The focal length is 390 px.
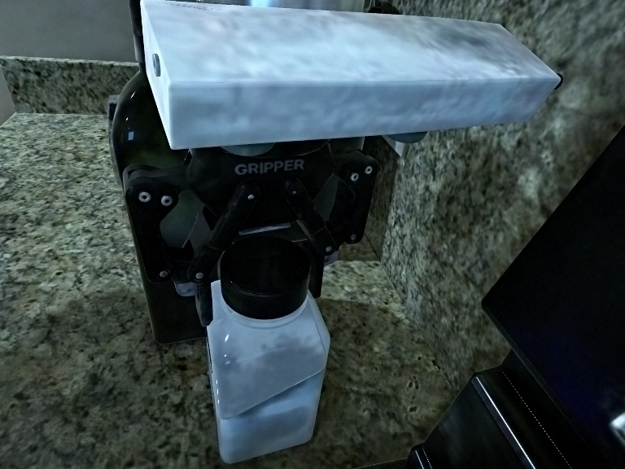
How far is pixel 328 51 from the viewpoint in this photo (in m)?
0.106

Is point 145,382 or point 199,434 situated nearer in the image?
point 199,434

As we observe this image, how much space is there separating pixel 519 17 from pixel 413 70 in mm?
225

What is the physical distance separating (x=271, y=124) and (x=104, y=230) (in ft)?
1.617

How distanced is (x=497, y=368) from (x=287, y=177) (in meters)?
0.156

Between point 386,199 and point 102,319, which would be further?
point 386,199

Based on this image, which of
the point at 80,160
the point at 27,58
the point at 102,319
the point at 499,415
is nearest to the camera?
the point at 499,415

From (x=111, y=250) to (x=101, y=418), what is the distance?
0.227m

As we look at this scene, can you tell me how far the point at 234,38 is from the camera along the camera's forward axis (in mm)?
99

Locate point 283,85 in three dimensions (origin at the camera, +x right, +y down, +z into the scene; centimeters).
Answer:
(-0.7, -3.6, 9.3)

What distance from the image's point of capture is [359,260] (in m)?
0.522

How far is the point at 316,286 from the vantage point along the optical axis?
10.61 inches

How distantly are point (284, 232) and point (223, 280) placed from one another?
269 millimetres

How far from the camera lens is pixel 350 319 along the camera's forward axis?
0.434m

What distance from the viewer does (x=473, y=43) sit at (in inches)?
5.21

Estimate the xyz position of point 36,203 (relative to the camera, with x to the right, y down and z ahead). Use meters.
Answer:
(-0.390, -0.043, 0.549)

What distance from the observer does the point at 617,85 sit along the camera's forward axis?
21.1 cm

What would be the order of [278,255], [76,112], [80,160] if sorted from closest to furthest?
[278,255] → [80,160] → [76,112]

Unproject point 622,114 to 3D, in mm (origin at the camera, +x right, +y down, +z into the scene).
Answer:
(167, -65, 209)

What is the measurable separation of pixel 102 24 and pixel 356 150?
2.495 ft

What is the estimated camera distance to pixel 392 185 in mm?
478

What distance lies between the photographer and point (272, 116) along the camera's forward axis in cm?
10.0

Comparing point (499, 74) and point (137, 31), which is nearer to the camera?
point (499, 74)
